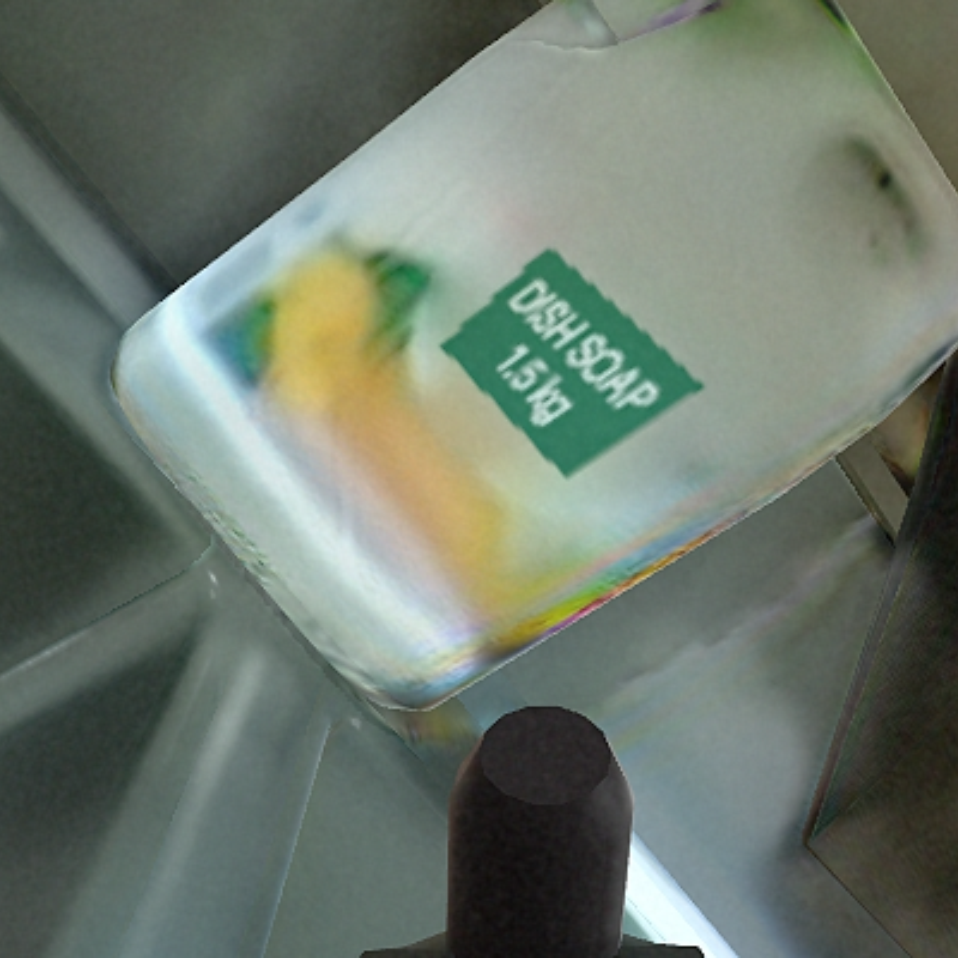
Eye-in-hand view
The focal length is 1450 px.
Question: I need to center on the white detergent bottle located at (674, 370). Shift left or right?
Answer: right

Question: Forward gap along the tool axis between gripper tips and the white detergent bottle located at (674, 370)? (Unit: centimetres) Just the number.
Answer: 16.7

